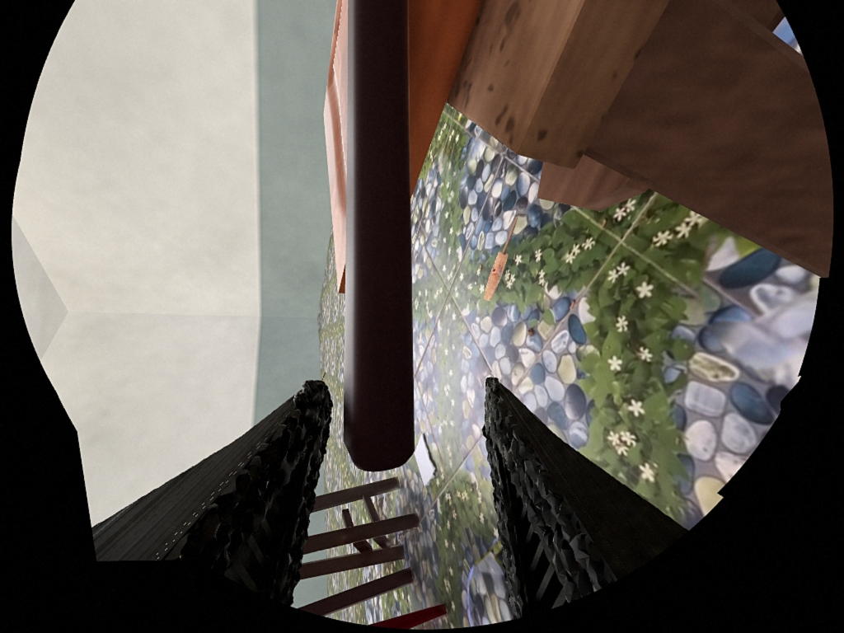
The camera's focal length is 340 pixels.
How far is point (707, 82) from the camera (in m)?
0.078
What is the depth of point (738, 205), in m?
0.097
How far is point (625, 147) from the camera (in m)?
0.087
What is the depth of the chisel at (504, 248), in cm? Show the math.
Physical size ≈ 19.3 cm
Opposite edges: (487, 299), (515, 216)
Size in pixels = √((515 − 487)² + (299 − 216)²) = 88 px
Distance from the camera = focal length × physical size / size in pixels = 340 × 19.3 / 88 = 74.6 cm
